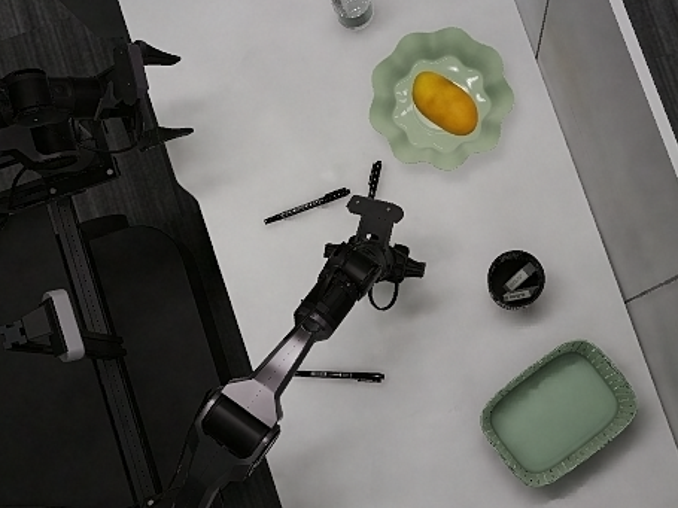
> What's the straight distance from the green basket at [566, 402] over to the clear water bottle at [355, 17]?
0.67 m
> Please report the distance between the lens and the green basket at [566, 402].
2.03 m
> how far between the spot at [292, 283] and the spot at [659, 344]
0.57 m
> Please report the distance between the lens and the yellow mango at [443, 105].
2.04 m
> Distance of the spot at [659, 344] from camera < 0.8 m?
nope
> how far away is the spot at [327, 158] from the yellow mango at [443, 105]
0.20 m
